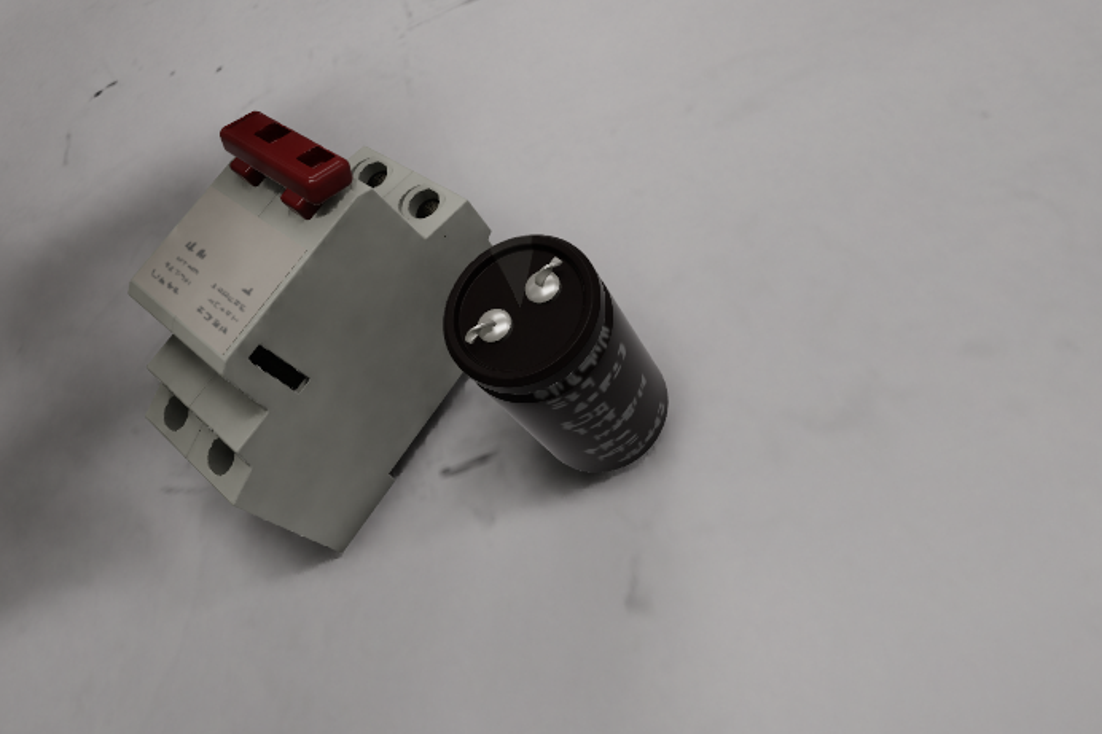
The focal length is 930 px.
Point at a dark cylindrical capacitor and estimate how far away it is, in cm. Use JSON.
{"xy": [597, 368], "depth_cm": 15.4}
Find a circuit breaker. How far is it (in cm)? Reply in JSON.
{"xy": [341, 301], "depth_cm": 16.9}
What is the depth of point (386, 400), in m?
0.190
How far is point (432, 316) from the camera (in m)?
0.190
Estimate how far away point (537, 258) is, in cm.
16.0
